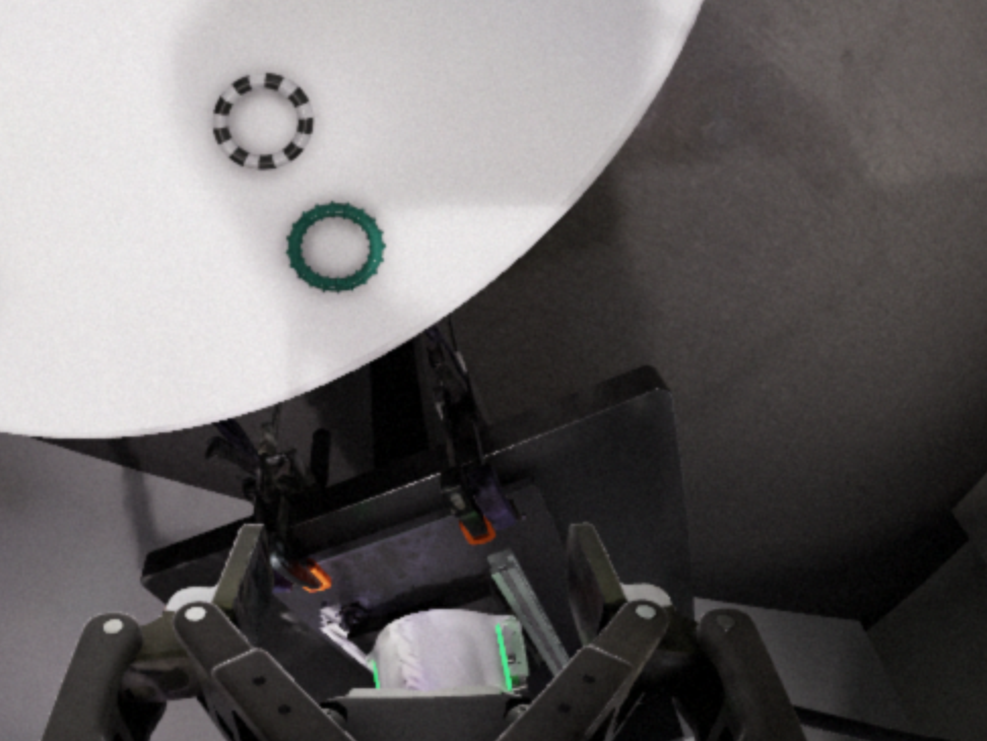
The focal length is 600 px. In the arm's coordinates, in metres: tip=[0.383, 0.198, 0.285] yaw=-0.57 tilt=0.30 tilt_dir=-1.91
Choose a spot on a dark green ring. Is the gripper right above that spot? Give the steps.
Dark green ring: at (362, 273)
Where the gripper would land: (384, 229)
Error right in the image ~ -0.015 m
Error up in the image ~ -0.026 m
Image right, in the arm's axes = (cos(yaw), sin(yaw)) = (cos(-0.57), sin(-0.57)) = (0.842, -0.540)
Image up, in the arm's axes = (-sin(yaw), cos(yaw)) = (0.540, 0.842)
Move = error right * image right + error up * image up = -0.015 * (0.842, -0.540) + (-0.026) * (0.540, 0.842) = (-0.027, -0.014) m
New position = tip + move = (0.383, 0.198) + (-0.027, -0.014) = (0.356, 0.184) m
Length of the move = sqrt((-0.027)**2 + (-0.014)**2) = 0.030 m
Lined up (within 0.02 m)? 0.030 >= 0.02, so no
